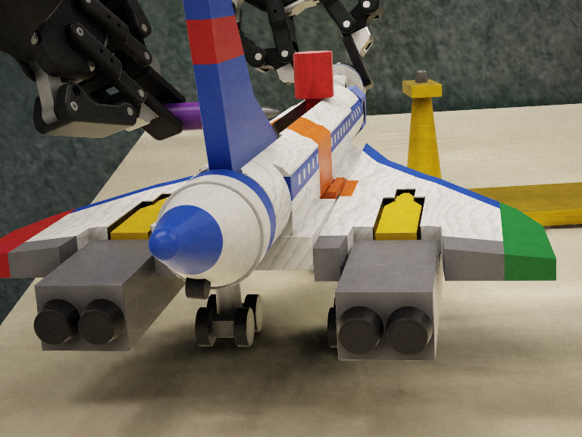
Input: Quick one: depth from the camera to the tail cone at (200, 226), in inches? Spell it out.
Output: twelve inches
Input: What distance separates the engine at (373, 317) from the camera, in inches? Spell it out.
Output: fourteen inches
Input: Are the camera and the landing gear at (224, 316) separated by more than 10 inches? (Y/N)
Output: Y
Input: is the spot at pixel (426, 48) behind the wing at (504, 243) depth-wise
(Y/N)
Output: Y
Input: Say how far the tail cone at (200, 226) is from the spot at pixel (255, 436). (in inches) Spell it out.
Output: five inches
